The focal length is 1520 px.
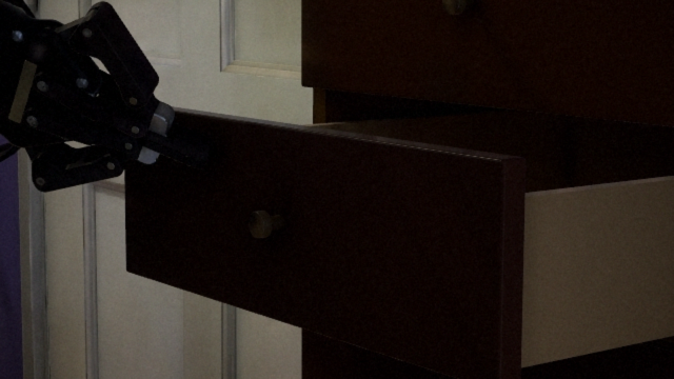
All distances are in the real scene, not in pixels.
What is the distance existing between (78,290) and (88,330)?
0.204 ft

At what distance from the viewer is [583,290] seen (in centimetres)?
75.7

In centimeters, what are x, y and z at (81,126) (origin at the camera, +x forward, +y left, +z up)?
(87.3, 14.7, 3.6)

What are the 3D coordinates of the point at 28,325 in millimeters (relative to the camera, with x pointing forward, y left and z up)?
(2376, 482, -213)

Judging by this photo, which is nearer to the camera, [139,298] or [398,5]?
[398,5]

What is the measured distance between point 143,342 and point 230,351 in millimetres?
236

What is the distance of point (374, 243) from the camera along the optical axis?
0.780m

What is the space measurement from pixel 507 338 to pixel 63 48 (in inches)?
12.26

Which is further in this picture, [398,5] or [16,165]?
[16,165]

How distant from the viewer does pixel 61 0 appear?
224.4 centimetres

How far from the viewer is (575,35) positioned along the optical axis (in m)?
0.849

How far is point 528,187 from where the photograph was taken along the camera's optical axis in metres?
1.178

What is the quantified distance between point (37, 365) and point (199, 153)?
62.25 inches

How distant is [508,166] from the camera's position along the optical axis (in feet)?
2.298

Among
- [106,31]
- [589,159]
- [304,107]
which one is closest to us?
[106,31]

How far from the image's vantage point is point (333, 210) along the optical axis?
2.643ft

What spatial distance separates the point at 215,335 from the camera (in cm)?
198.0

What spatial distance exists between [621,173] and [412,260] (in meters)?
0.441

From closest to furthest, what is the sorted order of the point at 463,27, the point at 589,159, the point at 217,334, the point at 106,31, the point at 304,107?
the point at 106,31, the point at 463,27, the point at 589,159, the point at 304,107, the point at 217,334

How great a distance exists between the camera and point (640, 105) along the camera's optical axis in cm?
81.5

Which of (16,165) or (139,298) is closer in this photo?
(139,298)

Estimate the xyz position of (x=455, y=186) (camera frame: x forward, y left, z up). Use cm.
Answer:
(72.6, -5.7, 0.1)

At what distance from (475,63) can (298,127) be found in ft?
0.463
